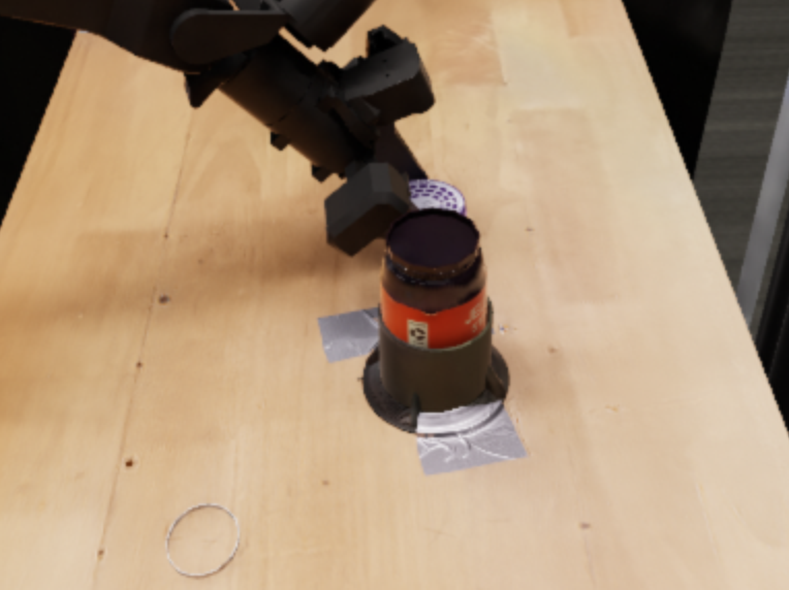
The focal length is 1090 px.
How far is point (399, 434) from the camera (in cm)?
74.3
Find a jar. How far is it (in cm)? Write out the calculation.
Pixel: (426, 285)
Edges: (433, 206), (433, 348)
Size in pixels = 348 - 206 = 142 px
Physical size ≈ 9.4 cm
Distance = focal length × physical size / size in pixels = 1090 × 9.4 / 142 = 72.2 cm
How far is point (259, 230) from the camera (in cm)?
91.1
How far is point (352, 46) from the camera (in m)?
1.137
